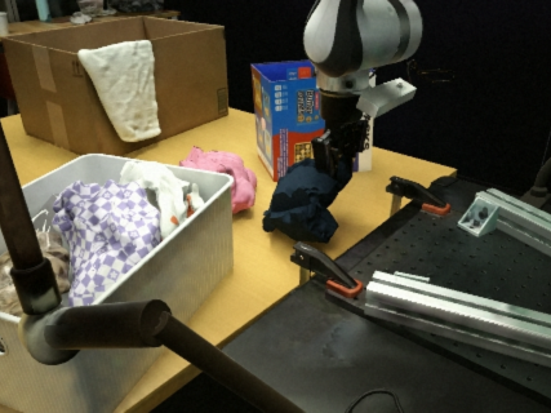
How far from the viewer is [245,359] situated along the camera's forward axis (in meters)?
0.556

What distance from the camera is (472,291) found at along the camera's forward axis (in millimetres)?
635

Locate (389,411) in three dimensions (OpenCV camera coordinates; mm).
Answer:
(110, 199, 494)

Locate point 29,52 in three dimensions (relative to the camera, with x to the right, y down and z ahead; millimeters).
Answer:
(-608, -381, 1259)

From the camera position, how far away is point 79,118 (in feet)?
4.046

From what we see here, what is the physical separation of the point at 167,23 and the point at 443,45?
1507mm

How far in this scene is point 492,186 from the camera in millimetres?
2594

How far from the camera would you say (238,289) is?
80.0cm

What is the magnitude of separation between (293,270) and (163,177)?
26.3 centimetres

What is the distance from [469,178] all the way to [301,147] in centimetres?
181.6

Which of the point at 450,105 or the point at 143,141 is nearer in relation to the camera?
the point at 143,141

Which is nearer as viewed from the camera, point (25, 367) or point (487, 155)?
point (25, 367)

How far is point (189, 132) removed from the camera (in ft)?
4.751

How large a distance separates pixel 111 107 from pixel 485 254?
2.906 feet

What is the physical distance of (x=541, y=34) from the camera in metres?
2.202

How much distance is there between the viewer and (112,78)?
118.0cm

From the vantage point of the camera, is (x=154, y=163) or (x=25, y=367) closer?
(x=25, y=367)
